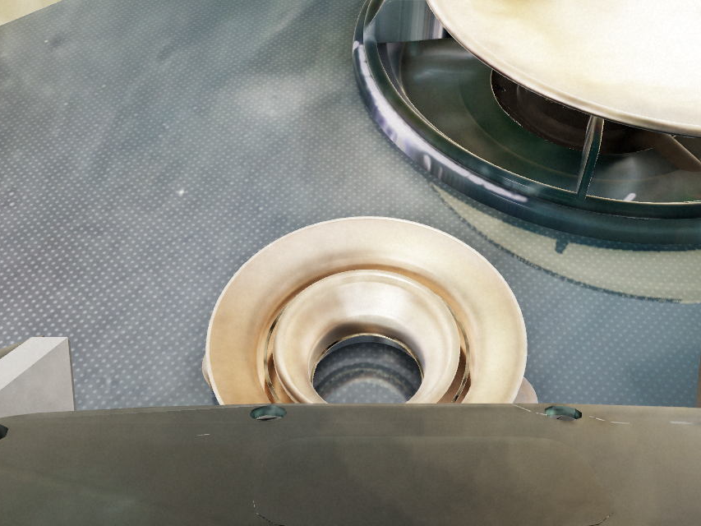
Prompt: Depth of the spot at column 405, row 11 from the viewer? Give it in inches. Digits only.
Response: 12

Prompt: Depth of the spot at column 225, row 243 from the viewer? Give it in inches. Digits only.
Response: 10

Prompt: Depth of the spot at column 87, row 140 from the viewer? Give it in inches. Digits only.
Response: 11

Prompt: Depth of the spot at column 98, row 431 from the viewer? Give it in inches. Digits only.
Response: 2

Prompt: Depth of the spot at column 629, row 200 from the viewer? Give it in inches. Digits only.
Response: 11

Prompt: Depth of the spot at column 112, row 189 from the viewer? Give it in inches. Digits only.
Response: 11

Prompt: What's the as-the-crow-flies distance from the spot at column 151, row 60 to the spot at column 405, row 11? Give it in inches. Digits only.
Response: 4

Prompt: How far from the camera would you say the spot at column 151, row 60 is? Give it in inches. Digits only.
Response: 12

